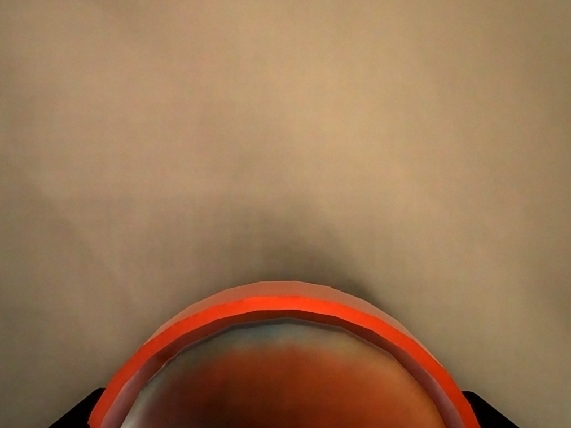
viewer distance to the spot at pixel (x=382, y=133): 5.1 in
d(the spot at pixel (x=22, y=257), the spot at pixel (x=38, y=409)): 1.1 in
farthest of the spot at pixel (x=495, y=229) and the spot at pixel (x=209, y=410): The spot at pixel (x=495, y=229)
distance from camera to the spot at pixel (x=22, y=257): 5.1 in
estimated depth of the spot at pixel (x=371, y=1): 5.0 in
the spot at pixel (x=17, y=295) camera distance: 5.1 in
